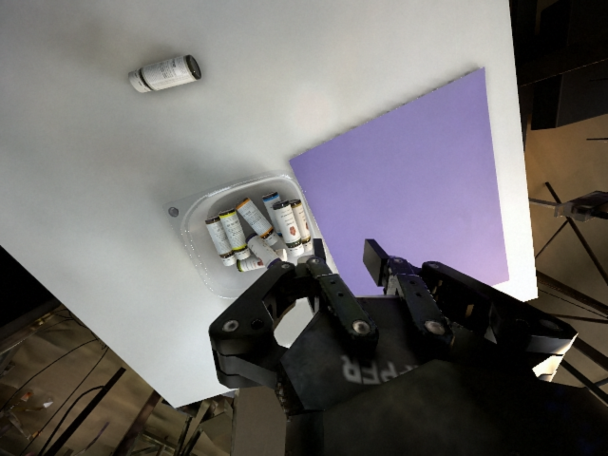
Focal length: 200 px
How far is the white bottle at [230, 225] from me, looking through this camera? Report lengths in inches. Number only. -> 11.5
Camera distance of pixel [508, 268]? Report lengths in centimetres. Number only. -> 33.5
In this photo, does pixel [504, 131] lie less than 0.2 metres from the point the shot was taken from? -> no
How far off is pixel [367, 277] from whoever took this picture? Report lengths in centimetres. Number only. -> 34.5
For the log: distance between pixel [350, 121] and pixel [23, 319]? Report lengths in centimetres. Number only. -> 189.5
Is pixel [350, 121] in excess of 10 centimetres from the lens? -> yes
